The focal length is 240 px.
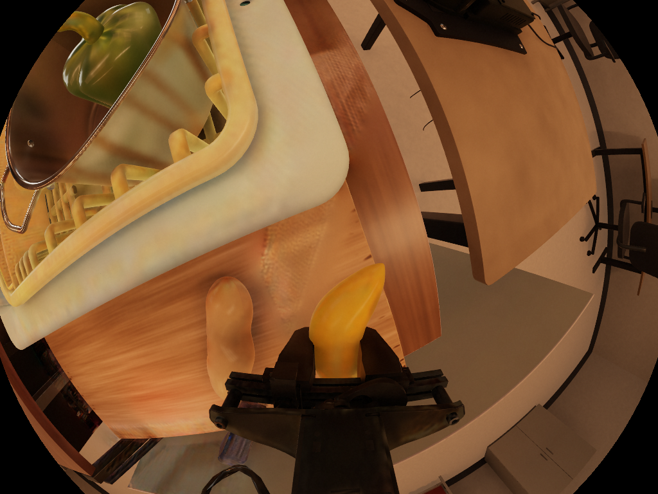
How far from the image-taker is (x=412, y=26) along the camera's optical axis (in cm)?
16.2

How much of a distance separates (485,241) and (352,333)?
19.1 centimetres

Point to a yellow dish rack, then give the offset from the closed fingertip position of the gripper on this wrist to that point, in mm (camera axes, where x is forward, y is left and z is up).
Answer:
[211,162], offset (-76, 36, 79)

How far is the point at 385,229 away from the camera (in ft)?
0.59

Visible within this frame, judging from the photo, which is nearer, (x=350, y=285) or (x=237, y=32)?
(x=237, y=32)

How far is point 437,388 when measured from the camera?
85 mm

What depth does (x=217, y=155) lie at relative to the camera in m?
0.06

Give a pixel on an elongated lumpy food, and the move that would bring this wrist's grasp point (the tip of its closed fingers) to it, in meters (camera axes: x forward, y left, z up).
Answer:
(225, 355), offset (-0.003, 0.069, -0.012)

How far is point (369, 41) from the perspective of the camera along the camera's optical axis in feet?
2.41

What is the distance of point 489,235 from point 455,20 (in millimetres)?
258

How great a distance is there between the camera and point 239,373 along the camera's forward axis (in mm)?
95

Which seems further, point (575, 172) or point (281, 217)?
point (575, 172)

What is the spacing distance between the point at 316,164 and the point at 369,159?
110mm

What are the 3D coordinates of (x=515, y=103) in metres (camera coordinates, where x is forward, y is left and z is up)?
(0.197, -0.235, 0.180)

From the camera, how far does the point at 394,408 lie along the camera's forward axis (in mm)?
70

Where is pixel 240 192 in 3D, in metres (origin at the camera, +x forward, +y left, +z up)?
(0.068, 0.027, 0.017)

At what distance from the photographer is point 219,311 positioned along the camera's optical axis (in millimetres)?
126

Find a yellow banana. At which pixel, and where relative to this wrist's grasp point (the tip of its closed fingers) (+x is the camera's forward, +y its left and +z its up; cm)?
[353, 315], offset (-2.6, -0.7, 2.5)

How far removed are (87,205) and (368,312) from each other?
0.429 ft

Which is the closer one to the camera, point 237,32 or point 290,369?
point 237,32
